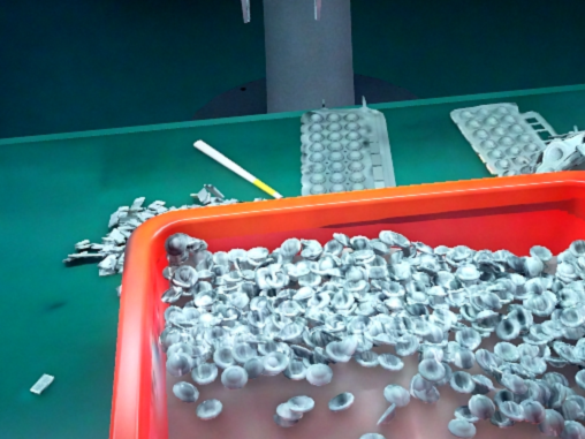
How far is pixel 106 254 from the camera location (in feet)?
3.35

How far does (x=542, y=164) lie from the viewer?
1.03 meters

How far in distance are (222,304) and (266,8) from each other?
1056 millimetres

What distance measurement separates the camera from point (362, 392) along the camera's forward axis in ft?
2.34

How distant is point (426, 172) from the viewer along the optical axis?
3.700 feet

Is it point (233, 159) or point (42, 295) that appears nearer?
point (42, 295)

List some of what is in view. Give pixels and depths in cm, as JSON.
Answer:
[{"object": "gray molded sheet", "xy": [323, 151], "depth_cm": 117.2}]

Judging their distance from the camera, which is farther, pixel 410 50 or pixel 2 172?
pixel 410 50

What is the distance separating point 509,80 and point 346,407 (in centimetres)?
226.4

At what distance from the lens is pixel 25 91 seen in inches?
113.96

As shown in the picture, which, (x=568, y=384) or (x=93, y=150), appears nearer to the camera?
(x=568, y=384)

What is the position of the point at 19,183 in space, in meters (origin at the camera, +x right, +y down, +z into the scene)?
(-0.334, -0.044, 1.149)

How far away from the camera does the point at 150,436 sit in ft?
2.24

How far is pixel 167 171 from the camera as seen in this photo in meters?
1.16

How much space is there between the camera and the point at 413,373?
72.2cm

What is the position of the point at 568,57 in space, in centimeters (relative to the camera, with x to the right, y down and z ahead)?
(84.6, -49.8, 290.4)

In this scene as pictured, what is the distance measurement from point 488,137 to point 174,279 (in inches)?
20.54

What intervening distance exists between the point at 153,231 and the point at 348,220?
0.580 ft
